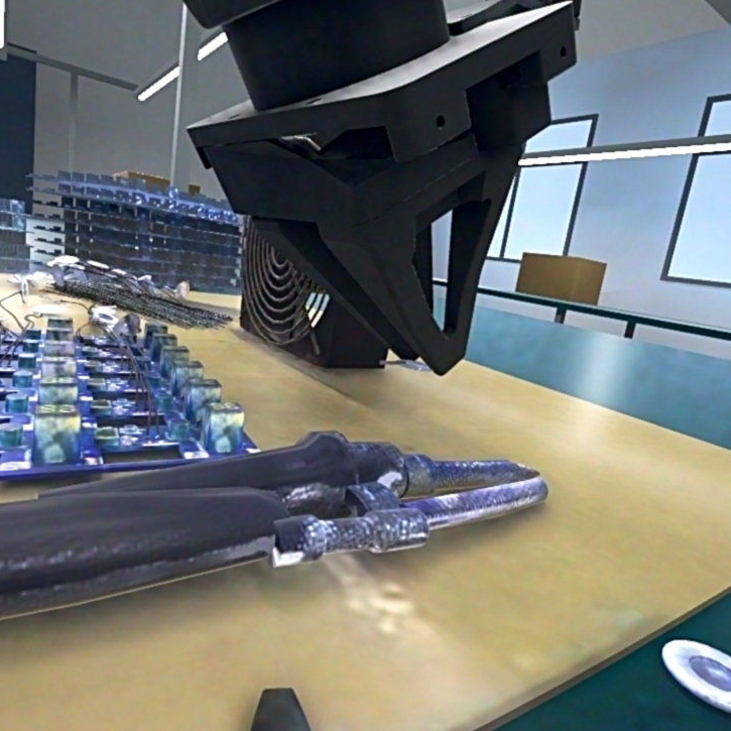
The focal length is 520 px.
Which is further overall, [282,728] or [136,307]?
[136,307]

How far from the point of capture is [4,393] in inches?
6.25

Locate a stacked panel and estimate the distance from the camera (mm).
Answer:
(172, 206), 543 mm

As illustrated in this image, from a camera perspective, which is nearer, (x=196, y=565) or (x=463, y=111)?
(x=196, y=565)

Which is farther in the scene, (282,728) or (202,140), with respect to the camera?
(202,140)

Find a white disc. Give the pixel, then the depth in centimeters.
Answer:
[720, 679], 8.7 centimeters

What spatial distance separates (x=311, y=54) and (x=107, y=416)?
11.1 centimetres

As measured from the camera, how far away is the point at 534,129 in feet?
0.453

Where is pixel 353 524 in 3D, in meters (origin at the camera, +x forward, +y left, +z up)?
(0.093, 0.002, -0.029)

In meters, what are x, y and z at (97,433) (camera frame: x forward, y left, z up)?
(0.133, 0.068, -0.017)

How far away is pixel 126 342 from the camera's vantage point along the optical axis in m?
0.235

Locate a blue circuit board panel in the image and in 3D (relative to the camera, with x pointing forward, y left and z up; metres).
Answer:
(67, 430), at (0.119, 0.068, -0.015)

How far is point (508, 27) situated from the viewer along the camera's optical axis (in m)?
0.117

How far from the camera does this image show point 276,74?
0.124 metres

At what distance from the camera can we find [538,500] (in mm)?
138

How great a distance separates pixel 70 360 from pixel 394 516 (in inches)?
4.72

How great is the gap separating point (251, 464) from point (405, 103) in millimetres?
74

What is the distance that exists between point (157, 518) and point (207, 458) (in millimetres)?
54

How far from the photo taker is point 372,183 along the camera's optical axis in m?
0.123

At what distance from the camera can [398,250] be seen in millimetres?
136
